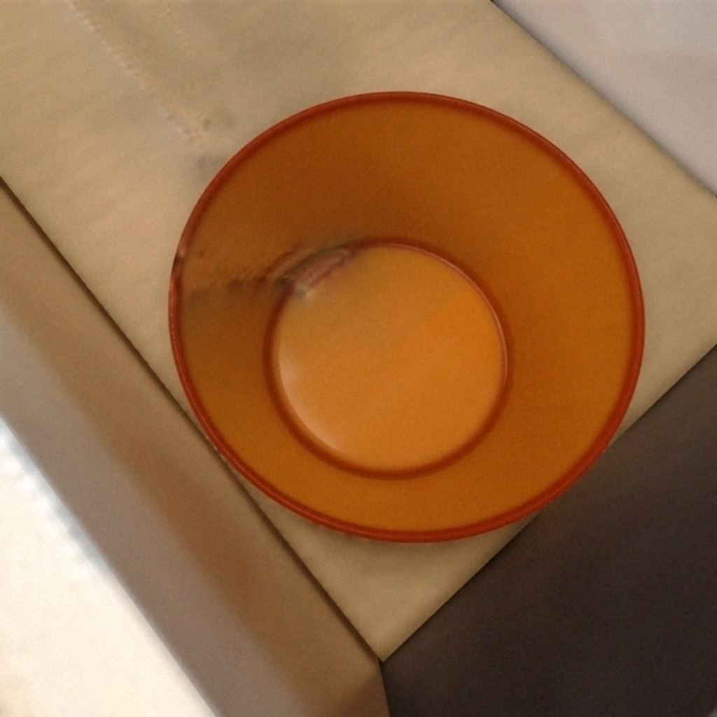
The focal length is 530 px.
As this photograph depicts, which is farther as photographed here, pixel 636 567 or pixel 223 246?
pixel 223 246

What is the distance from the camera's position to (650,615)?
0.205 ft

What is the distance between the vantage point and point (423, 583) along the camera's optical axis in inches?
4.64

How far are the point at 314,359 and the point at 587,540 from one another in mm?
69

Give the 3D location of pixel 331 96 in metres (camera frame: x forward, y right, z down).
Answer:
(0.149, -0.008, -0.074)

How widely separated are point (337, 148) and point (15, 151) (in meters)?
0.093

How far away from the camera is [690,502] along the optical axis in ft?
0.255

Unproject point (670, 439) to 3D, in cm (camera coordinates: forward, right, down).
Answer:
(10.3, 6.1, 1.6)

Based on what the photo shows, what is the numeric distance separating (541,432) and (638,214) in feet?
0.258

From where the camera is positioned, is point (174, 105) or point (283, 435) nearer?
point (283, 435)

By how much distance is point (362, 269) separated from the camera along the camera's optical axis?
0.133 metres

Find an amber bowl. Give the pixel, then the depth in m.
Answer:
(356,374), 0.126 m

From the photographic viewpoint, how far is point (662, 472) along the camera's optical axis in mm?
93

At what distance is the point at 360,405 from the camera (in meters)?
0.124

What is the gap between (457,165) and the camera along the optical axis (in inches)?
4.35

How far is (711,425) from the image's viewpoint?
0.311ft

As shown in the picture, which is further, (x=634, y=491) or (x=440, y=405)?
(x=440, y=405)

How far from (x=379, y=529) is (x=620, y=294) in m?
0.059
